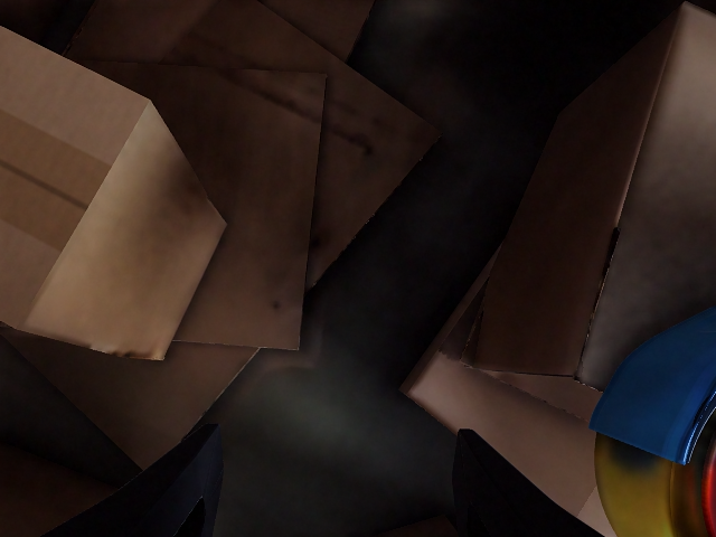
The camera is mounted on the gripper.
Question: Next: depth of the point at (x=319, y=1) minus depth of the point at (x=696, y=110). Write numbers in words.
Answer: two hundred eighty-two millimetres

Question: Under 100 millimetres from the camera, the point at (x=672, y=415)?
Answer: no

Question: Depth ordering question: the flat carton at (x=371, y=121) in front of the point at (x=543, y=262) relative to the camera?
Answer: no

